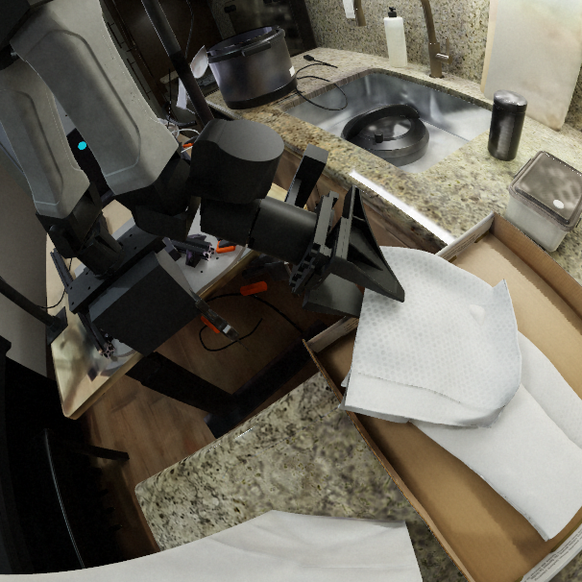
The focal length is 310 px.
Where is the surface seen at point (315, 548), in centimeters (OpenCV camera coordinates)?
(2.0, 22.4, 19.8)

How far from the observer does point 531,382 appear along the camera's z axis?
252 mm

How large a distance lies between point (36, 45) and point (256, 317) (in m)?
1.373

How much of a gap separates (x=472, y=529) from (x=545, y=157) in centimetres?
54.4

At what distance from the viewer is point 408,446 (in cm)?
28.3

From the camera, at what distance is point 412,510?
247mm

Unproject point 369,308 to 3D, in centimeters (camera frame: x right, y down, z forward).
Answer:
(7.6, 1.8, 28.8)

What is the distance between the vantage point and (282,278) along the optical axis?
644 millimetres

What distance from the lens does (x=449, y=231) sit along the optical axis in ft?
1.346

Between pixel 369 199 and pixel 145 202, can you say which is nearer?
pixel 145 202

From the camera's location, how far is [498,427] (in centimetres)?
24.1

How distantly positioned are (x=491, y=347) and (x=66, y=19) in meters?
0.468

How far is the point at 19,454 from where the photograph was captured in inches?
30.90

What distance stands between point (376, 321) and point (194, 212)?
20.9 centimetres

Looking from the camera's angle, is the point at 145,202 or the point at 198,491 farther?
the point at 198,491

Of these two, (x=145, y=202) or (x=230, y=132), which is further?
(x=145, y=202)

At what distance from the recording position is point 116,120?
18.3 cm
